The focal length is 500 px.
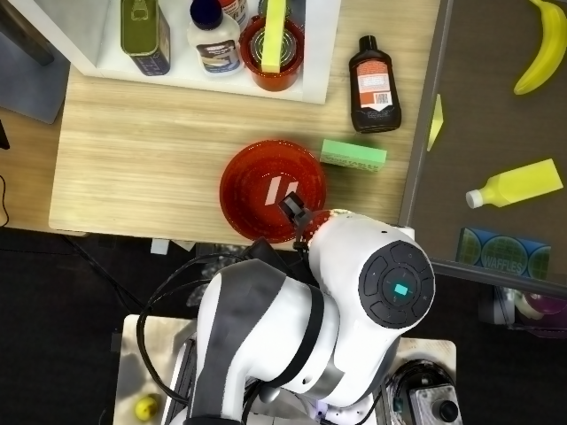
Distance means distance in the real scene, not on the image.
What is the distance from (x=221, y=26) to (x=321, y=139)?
250 mm

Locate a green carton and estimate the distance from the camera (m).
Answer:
(344, 158), 0.761 m

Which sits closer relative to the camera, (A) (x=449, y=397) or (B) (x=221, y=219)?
(B) (x=221, y=219)

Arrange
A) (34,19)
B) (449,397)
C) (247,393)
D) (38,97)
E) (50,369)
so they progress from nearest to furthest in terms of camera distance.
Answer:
(247,393), (34,19), (449,397), (38,97), (50,369)

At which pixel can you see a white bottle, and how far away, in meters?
(218,43), 0.681 meters

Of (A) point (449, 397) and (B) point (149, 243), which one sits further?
(B) point (149, 243)

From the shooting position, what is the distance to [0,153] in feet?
3.763

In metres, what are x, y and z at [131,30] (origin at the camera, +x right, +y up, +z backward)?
(-0.222, 0.266, -0.724)

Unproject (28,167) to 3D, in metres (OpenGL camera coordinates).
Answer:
(-0.585, 0.103, -1.140)

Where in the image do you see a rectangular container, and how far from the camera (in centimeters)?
(151, 40), 72.1 centimeters

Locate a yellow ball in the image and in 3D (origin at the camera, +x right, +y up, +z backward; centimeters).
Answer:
(146, 407), at (-26.4, -37.6, -95.6)

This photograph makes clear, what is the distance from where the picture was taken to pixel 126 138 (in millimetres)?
823

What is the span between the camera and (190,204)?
805mm

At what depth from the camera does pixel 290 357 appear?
1.375ft

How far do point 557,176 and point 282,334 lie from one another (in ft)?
1.821

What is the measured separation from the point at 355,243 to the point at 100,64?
1.921ft

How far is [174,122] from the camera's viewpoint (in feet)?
2.708

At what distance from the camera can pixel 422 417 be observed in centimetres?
88.0

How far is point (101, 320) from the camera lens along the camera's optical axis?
1.800 metres

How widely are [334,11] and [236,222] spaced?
0.329 m

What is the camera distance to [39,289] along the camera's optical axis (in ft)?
5.977
